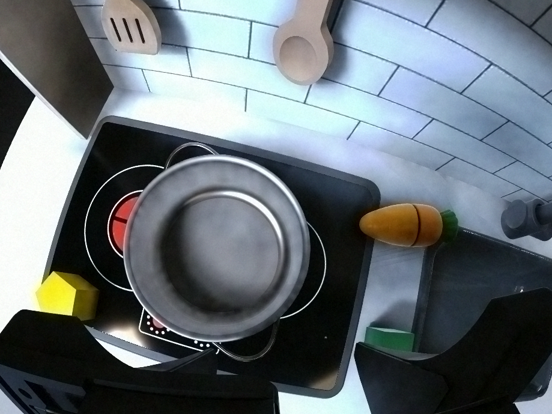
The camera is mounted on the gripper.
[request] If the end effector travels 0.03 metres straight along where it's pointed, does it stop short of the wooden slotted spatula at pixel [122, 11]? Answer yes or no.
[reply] yes
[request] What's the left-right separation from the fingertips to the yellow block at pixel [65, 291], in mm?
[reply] left: 157
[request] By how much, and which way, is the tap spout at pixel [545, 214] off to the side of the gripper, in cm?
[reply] right: 26.0
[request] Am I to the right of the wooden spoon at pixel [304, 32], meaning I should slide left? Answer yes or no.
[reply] no
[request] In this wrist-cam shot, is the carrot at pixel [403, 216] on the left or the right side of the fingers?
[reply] right
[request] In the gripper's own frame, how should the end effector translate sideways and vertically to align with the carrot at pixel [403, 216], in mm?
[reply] right: 98, up: 30
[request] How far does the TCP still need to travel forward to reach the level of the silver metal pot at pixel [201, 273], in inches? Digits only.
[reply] 3.4
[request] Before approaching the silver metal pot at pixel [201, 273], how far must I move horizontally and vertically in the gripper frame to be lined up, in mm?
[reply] left: 63, down: 10
